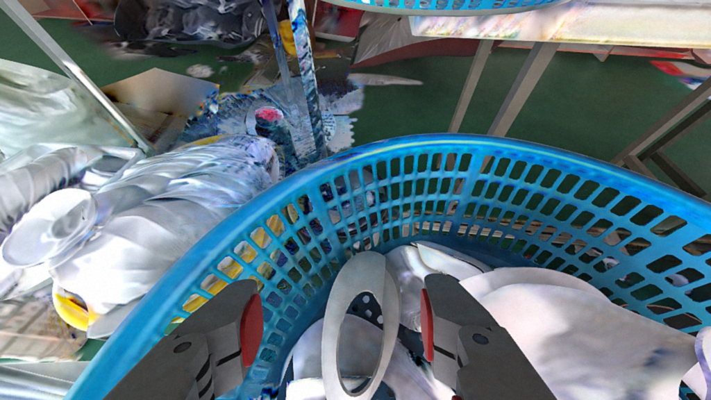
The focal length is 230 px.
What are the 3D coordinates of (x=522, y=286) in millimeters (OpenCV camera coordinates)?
(115, 59, 155)

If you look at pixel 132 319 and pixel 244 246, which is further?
pixel 244 246

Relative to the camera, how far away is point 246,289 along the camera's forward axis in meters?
0.136

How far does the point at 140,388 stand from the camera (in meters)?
0.074

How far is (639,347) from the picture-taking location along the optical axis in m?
0.111

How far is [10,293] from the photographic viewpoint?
505mm

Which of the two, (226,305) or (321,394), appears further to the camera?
(321,394)

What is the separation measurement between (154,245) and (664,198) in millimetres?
678

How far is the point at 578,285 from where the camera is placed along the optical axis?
0.180 metres

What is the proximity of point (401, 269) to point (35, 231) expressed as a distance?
0.700 m

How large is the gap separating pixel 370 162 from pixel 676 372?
0.225m

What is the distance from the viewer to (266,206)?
20.3 centimetres

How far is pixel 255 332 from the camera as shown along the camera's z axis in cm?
12.8

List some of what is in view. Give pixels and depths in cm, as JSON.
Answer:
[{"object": "blue mesh basket", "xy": [251, 217], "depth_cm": 19.6}]

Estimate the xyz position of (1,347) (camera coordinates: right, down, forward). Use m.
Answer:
(-0.796, 0.332, 0.508)

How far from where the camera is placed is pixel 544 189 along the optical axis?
0.256 meters

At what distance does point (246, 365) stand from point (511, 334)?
157mm

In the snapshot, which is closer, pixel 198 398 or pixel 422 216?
pixel 198 398
